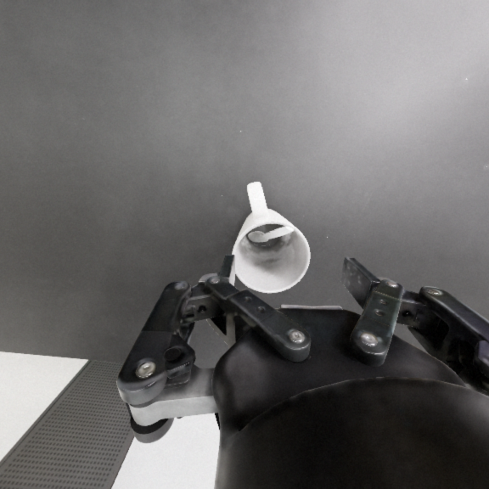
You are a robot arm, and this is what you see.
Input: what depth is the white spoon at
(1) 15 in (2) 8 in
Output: 2
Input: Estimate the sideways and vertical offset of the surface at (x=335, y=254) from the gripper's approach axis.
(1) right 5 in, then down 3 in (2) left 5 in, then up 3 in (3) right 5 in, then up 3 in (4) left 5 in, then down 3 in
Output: 1
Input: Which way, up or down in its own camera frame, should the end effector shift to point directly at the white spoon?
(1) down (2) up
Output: 2
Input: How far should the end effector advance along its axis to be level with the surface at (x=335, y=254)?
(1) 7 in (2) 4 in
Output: 1
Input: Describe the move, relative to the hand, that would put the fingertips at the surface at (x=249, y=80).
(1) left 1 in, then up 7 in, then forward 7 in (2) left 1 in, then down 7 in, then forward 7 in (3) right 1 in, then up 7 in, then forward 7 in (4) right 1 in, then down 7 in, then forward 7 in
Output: 1
